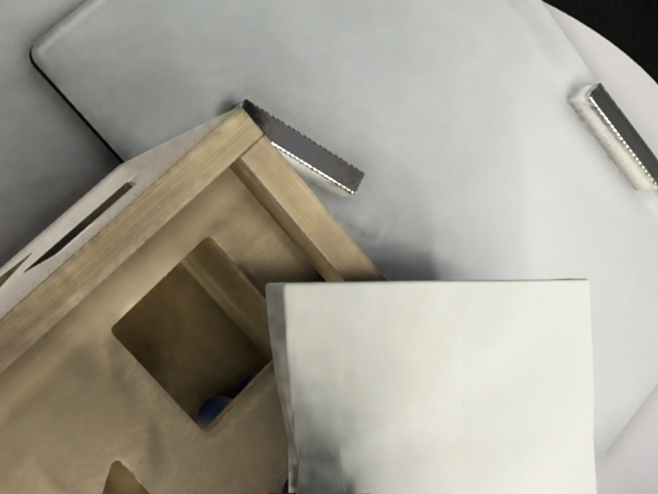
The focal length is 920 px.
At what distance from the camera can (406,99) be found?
0.401 m

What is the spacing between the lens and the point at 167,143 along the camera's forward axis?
0.281 m

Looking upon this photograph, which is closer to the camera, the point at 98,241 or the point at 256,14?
the point at 98,241

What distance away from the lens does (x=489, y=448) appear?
21.9 cm

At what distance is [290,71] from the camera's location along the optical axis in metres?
0.379

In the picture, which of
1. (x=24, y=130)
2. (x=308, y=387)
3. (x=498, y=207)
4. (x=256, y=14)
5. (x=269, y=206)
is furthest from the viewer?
(x=498, y=207)

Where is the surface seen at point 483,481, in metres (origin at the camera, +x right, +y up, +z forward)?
(0.036, -0.055, 0.217)

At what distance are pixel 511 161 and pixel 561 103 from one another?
0.134 feet

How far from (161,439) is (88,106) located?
16.2 cm

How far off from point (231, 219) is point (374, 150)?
0.169m

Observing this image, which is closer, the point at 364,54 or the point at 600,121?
the point at 364,54

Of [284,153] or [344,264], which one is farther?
[284,153]

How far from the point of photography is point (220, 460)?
0.232 metres

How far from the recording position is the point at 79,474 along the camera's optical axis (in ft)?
0.712

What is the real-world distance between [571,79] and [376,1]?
10.7cm

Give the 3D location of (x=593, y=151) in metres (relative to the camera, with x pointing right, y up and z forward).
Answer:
(0.127, 0.046, 0.444)

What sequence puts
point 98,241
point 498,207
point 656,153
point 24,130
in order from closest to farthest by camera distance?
1. point 98,241
2. point 24,130
3. point 498,207
4. point 656,153

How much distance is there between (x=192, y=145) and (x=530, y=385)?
0.103m

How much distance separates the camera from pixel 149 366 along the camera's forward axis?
351 mm

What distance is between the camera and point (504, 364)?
8.81 inches

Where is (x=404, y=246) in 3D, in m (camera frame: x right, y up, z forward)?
(0.033, 0.000, 0.399)

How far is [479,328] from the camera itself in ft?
0.718

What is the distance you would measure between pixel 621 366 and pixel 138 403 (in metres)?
0.294
